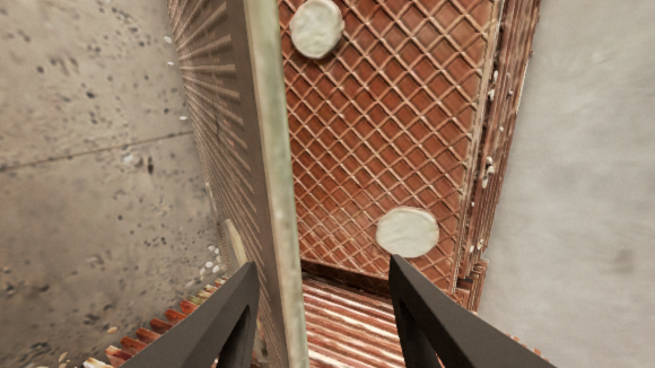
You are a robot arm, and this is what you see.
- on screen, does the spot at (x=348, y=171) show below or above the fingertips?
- above
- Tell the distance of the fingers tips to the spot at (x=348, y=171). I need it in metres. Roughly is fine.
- 0.15 metres
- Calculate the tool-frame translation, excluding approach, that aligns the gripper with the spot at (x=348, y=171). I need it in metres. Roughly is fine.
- right: 0.02 metres / down: 0.03 metres
